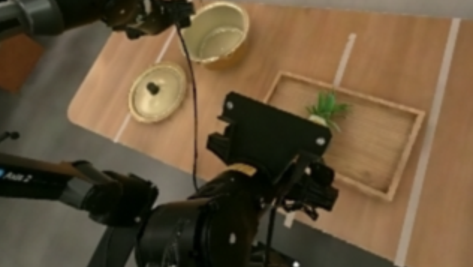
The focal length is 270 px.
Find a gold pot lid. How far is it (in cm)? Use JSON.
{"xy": [169, 83], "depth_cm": 65.0}
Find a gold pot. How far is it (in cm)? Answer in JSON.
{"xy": [207, 38], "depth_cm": 67.6}
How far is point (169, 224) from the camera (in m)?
0.176
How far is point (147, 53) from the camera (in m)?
0.731
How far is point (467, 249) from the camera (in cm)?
36.9
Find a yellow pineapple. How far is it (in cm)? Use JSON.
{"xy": [321, 116], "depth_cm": 45.2}
